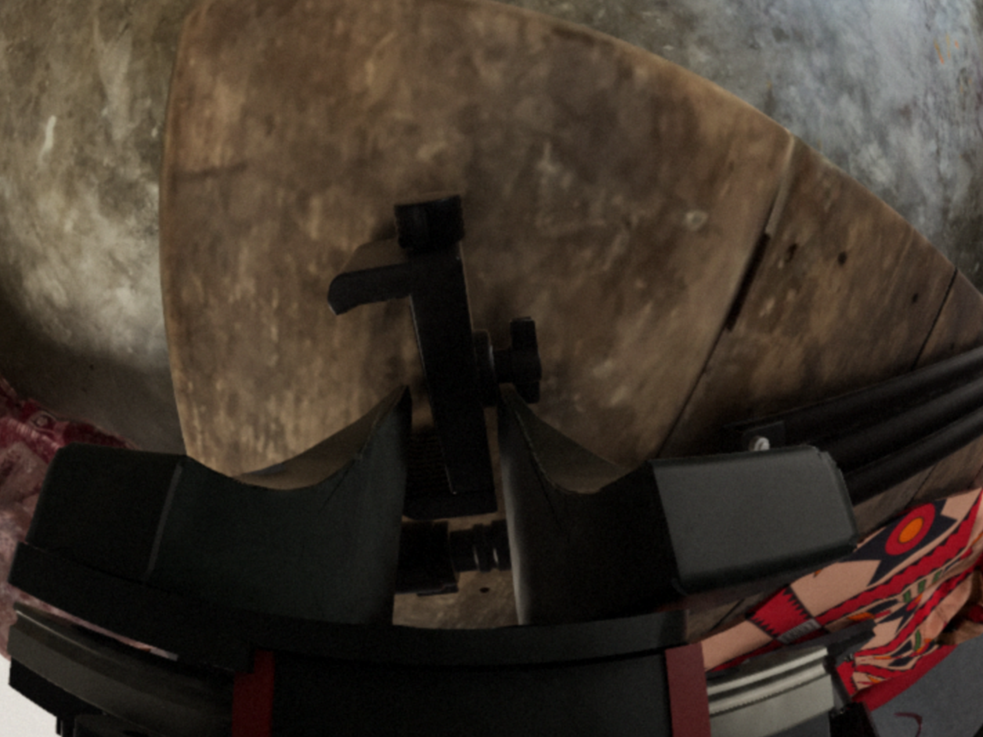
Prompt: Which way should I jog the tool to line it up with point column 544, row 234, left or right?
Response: Right.

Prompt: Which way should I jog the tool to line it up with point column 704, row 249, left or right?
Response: Right.

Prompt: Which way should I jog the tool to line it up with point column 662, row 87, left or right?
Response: Right.

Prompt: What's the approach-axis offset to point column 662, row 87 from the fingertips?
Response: 4.5 cm.

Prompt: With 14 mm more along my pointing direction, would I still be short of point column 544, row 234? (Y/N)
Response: Y.

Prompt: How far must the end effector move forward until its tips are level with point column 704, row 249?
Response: 2.8 cm.

